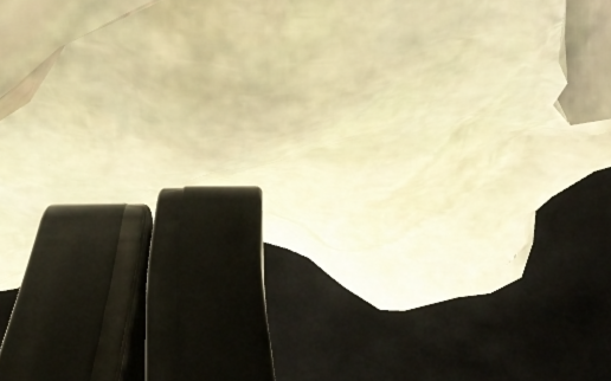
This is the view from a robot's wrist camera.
Comparing how far the point at (567, 258) and the point at (342, 172) are from the camera, the farther is the point at (567, 258).
The point at (29, 221) has a depth from the camera of 0.11 metres.
The straight-line distance between the point at (242, 71) and the point at (567, 258) is 0.08 metres.
The camera sees the point at (242, 71) at a depth of 0.09 metres.
